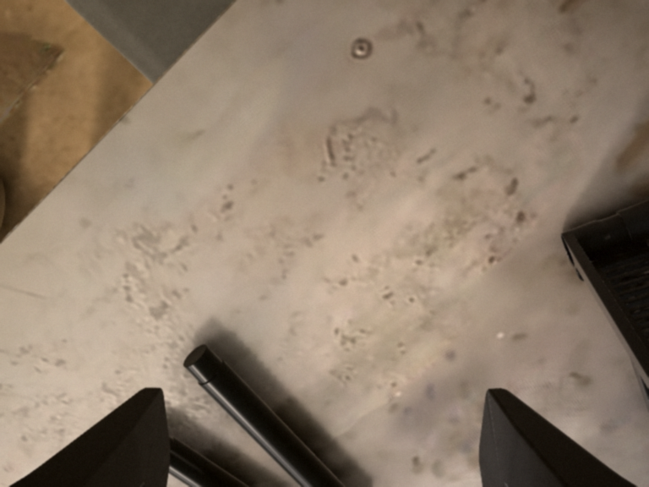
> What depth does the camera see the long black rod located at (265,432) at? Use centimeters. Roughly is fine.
39cm from the camera.
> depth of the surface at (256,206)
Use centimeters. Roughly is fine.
It's 35cm away.
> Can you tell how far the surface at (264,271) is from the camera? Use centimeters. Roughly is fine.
Depth: 37cm.
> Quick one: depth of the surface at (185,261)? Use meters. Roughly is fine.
About 0.37m.
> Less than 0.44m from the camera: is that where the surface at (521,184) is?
Yes
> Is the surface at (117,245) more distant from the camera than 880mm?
No
